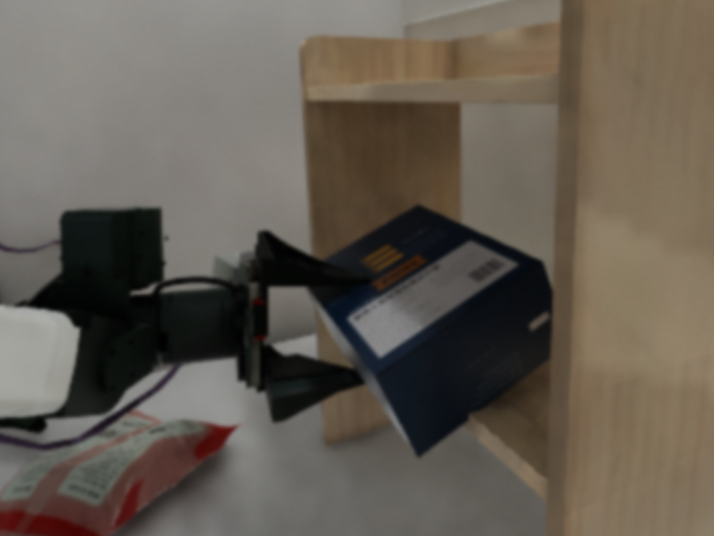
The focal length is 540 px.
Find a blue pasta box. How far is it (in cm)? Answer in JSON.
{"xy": [485, 301], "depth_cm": 34.9}
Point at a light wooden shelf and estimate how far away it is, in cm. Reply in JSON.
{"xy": [641, 123], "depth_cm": 26.5}
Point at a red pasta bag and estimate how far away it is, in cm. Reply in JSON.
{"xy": [43, 508], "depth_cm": 49.2}
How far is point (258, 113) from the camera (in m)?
0.910
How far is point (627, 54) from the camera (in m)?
0.252
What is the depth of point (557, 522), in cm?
28.8
